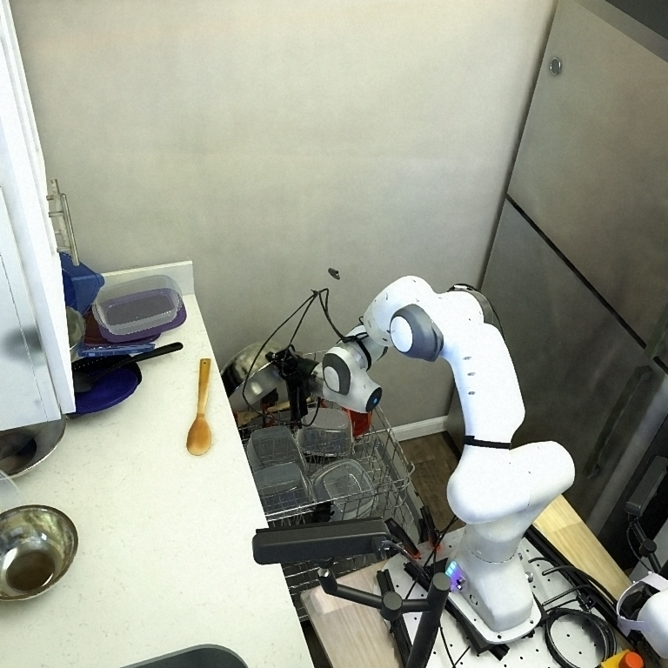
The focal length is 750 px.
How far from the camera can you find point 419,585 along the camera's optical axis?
1.65 metres

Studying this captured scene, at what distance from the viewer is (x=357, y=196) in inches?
81.33

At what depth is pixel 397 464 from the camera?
102.54 inches

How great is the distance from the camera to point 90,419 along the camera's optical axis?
68.76 inches

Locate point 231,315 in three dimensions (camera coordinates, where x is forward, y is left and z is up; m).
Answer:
(2.211, 0.301, 0.055)

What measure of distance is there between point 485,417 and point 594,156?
2.642ft

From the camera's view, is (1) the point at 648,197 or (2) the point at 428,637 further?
(1) the point at 648,197

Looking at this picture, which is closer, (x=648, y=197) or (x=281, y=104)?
(x=648, y=197)

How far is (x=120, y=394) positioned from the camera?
5.639 feet

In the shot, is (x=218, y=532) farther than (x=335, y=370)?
No

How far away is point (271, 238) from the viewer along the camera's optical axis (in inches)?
81.42

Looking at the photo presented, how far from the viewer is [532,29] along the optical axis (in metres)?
1.89

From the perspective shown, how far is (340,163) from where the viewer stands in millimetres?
1975

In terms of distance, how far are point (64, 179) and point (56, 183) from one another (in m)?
0.45

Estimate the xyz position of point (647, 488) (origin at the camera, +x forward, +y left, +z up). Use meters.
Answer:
(1.566, -0.654, -0.322)

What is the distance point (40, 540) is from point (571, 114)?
60.86 inches

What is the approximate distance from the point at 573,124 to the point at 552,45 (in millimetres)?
207
